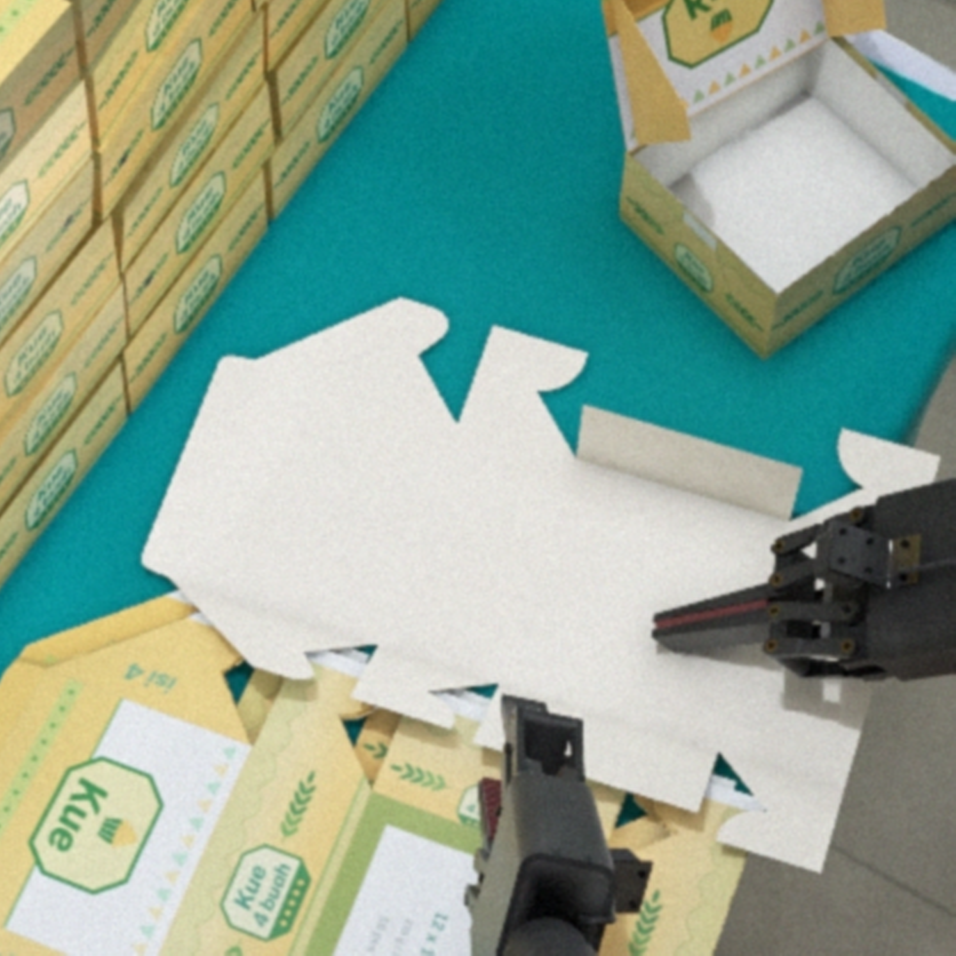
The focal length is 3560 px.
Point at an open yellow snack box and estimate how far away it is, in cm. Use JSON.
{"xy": [728, 1], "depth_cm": 195.2}
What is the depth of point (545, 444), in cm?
195.3
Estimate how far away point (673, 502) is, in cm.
193.5
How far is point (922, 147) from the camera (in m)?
1.988
